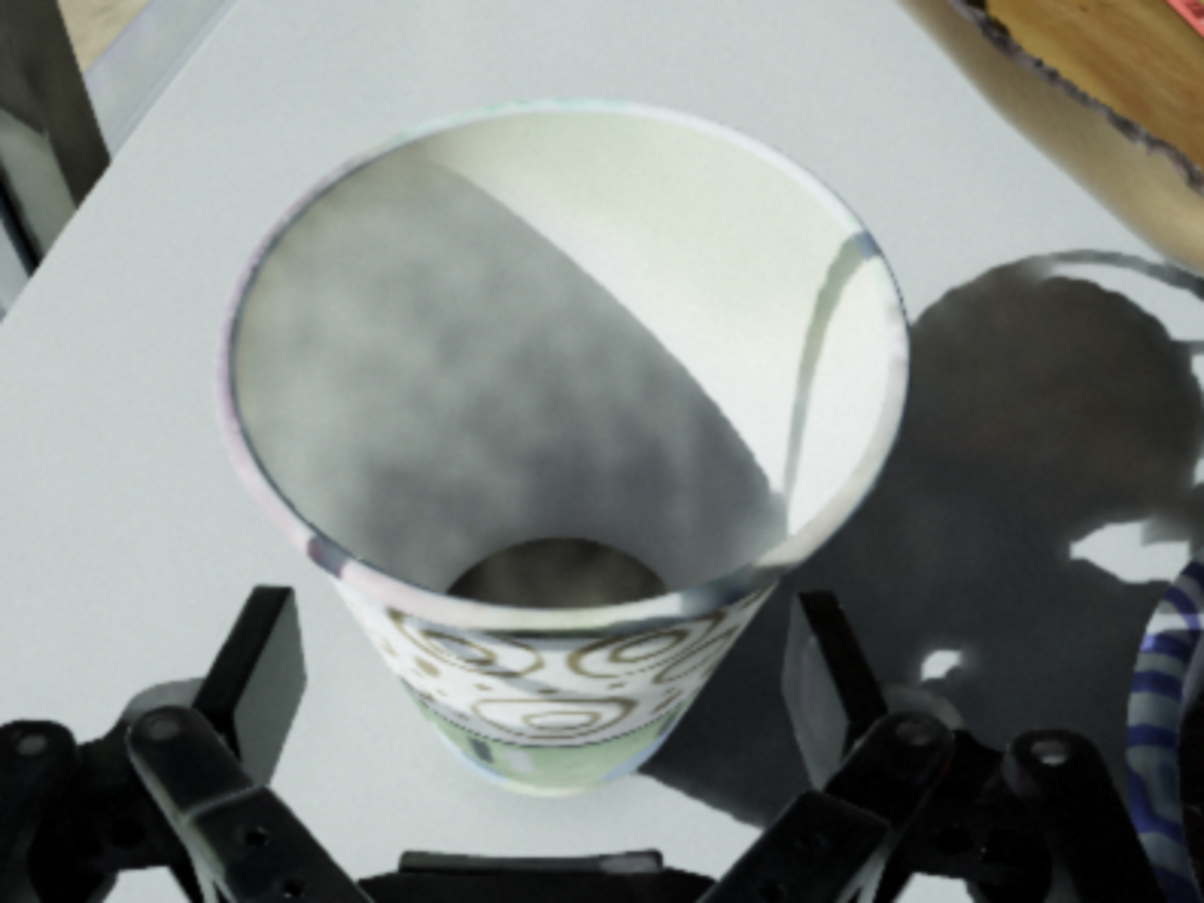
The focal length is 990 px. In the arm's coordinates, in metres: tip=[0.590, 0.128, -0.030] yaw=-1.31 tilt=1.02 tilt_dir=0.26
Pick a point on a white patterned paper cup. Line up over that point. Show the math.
White patterned paper cup: at (557, 421)
Going straight down, the gripper lands at: (544, 670)
Offset right in the image ~ 0.003 m
Offset up in the image ~ 0.038 m
Image right, in the arm's axes = (cos(yaw), sin(yaw)) = (cos(-1.31), sin(-1.31)) = (0.258, -0.966)
Image up, in the arm's axes = (-sin(yaw), cos(yaw)) = (0.966, 0.258)
Move = offset right * image right + offset up * image up = 0.003 * (0.258, -0.966) + 0.038 * (0.966, 0.258) = (0.037, 0.007) m
Goal = tip + move = (0.590, 0.128) + (0.037, 0.007) = (0.627, 0.135) m
Length of the move = sqrt(0.037**2 + 0.007**2) = 0.038 m
Lined up already (within 0.02 m)? 0.038 >= 0.02, so no
